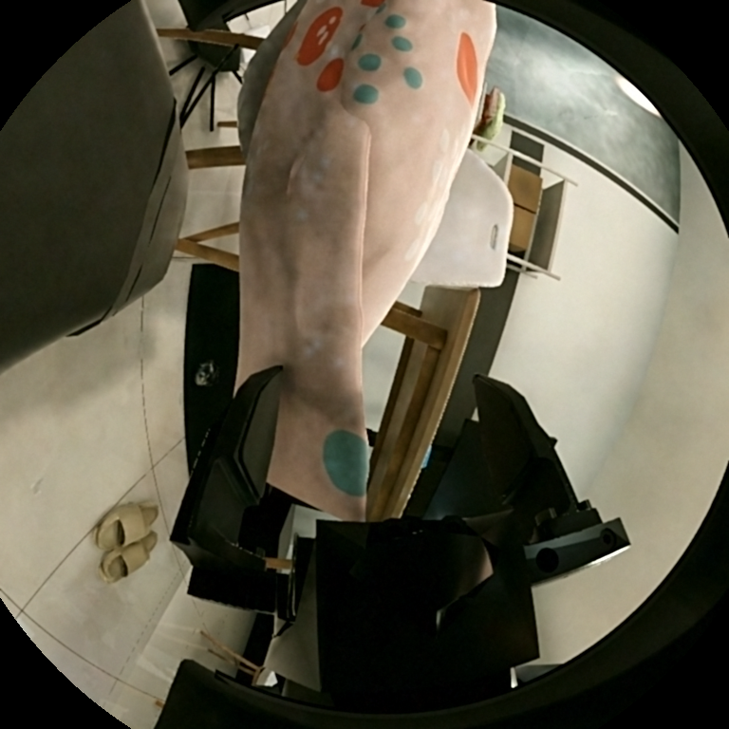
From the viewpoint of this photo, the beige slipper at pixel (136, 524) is 21.7 in away.
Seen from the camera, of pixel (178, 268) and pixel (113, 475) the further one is pixel (178, 268).
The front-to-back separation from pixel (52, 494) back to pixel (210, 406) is 28.5 in.
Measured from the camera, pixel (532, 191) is 49.6 in away.
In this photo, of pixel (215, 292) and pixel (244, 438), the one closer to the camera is pixel (244, 438).
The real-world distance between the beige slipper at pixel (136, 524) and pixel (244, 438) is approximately 33.7 in.
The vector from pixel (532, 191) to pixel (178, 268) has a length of 66.5 in.
